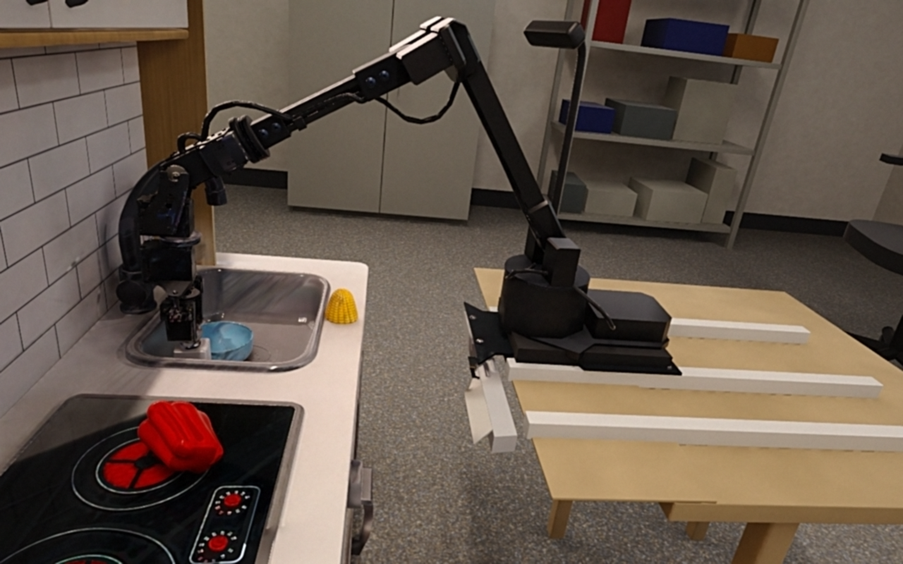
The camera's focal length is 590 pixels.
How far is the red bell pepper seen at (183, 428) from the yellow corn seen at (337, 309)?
11.4 inches

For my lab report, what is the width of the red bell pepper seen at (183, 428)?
2.6 inches

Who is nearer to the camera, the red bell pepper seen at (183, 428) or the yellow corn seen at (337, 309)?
The red bell pepper

